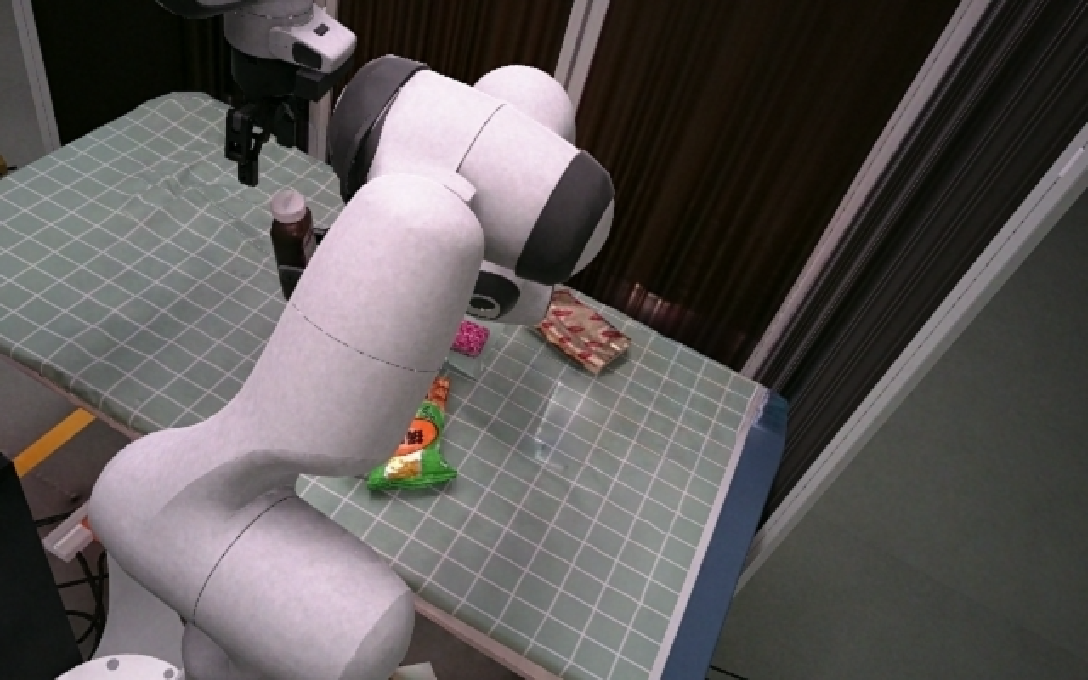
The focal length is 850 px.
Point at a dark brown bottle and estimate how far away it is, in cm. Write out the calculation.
Position in the image: (300, 237)
Opposite edges: (272, 243), (314, 236)
Apparent size = √((314 - 272)² + (243 - 236)²) = 43 px
Real size ≈ 5.6 cm
Depth = focal length × real size / apparent size = 850 × 5.6 / 43 = 110.7 cm
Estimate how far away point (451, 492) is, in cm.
110.0
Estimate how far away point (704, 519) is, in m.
1.168
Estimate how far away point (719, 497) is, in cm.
119.9
